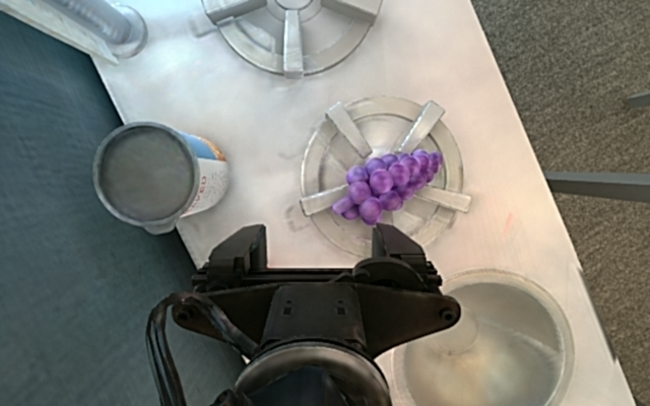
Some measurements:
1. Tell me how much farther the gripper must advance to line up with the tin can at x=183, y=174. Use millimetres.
40 millimetres.
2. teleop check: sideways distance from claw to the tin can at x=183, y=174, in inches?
3.3 inches to the left.
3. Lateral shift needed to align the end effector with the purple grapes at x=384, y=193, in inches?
1.8 inches to the right.
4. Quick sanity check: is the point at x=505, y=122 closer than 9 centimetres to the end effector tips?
No.
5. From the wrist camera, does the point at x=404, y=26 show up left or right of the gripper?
Right.
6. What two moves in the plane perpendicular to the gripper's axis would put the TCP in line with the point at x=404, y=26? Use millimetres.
67 millimetres to the right, 130 millimetres up.
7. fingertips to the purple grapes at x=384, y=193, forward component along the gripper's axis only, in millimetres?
76 millimetres.
